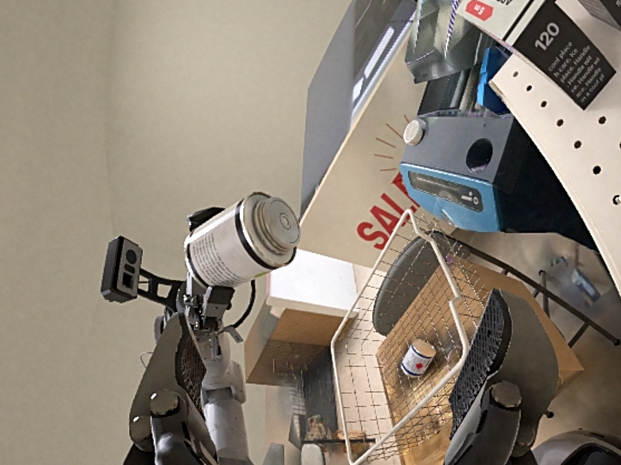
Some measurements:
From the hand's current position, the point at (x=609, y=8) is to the right.
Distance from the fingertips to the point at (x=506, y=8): 202 millimeters.
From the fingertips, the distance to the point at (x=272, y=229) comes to 142 millimeters.
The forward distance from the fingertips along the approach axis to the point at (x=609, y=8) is 114 millimeters.
